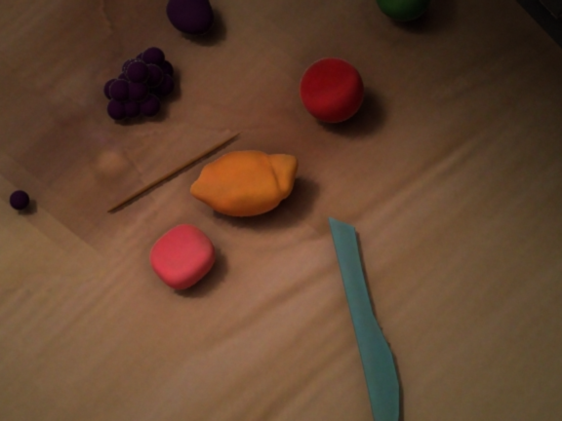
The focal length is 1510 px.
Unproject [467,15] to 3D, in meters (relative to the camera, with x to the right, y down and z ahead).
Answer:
(0.091, -0.095, 0.733)

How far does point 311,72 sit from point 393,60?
0.175 feet

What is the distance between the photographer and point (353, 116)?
70.6cm

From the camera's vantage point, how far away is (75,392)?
25.32 inches

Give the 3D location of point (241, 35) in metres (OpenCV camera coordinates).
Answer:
(-0.019, -0.084, 0.725)

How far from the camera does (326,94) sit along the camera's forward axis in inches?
26.80

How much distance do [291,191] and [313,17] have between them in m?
0.10

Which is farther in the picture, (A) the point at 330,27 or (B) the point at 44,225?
(A) the point at 330,27

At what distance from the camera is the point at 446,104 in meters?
0.71

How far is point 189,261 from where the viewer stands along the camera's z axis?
0.65 metres

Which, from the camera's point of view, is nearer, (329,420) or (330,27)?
(329,420)

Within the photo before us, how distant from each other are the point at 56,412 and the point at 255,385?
0.280 feet

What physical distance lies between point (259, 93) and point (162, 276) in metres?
0.11

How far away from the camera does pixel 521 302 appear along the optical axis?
66.5 centimetres

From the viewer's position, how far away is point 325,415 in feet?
2.10

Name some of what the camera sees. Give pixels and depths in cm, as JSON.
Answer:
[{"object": "knife", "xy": [378, 352], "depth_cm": 64.9}, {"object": "red ball", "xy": [334, 77], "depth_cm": 68.0}, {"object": "toothpick", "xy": [208, 152], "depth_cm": 69.3}]

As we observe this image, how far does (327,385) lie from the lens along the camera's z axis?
646mm
